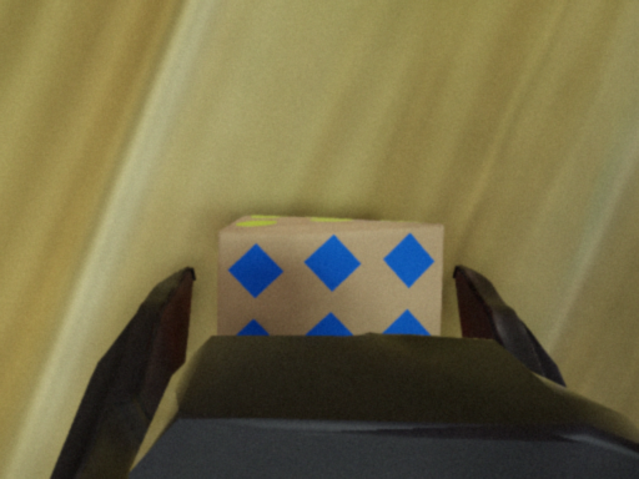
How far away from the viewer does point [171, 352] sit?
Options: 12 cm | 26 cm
12 cm
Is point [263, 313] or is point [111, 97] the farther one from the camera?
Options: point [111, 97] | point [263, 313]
point [111, 97]
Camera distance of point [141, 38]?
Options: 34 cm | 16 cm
16 cm
